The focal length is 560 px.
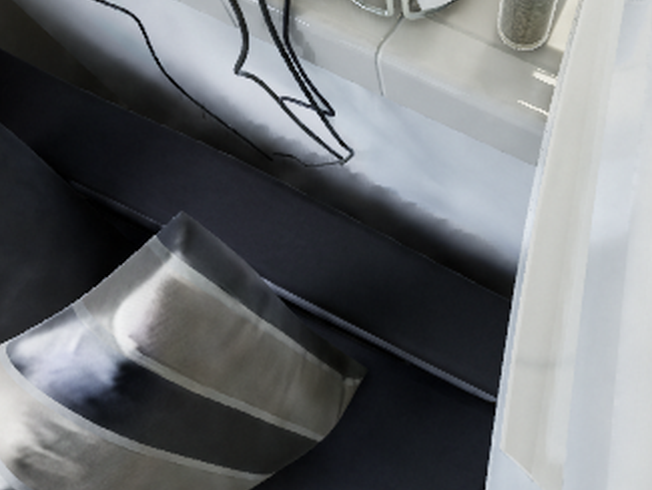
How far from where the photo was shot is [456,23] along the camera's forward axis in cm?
45.4

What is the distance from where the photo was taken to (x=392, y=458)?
32.87 inches

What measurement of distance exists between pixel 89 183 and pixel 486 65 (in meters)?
0.589

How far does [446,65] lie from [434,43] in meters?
0.025

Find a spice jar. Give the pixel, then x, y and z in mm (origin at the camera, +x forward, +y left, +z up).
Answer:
(540, 1), at (378, -154, 173)

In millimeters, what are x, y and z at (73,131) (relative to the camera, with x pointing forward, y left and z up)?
(861, 314, 149)

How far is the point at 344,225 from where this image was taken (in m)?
0.751

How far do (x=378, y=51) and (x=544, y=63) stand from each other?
0.134 meters

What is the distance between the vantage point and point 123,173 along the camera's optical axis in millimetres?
831

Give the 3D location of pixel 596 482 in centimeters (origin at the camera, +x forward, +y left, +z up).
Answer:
(9.4, -5.0, -4.4)

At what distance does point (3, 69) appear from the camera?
0.904 m

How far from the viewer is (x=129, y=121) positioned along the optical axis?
0.850 meters

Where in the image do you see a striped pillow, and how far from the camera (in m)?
[75,432], 0.592 m

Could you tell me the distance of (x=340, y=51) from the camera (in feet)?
1.584

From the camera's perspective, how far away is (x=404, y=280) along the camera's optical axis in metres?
0.717
